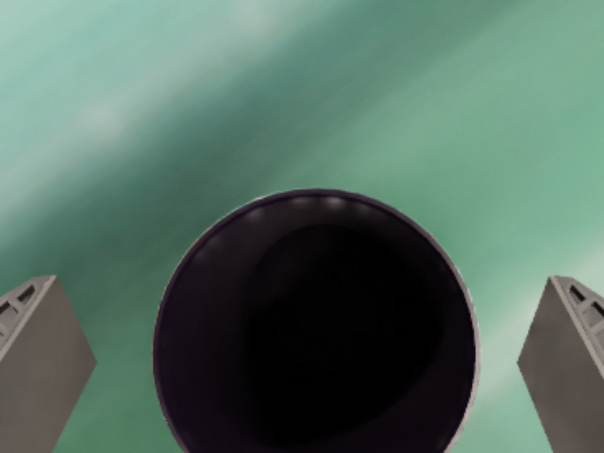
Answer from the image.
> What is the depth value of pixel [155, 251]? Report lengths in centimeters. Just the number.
19
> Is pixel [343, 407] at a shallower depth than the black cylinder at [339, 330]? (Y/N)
Y
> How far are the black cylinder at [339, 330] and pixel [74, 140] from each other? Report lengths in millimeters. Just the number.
128
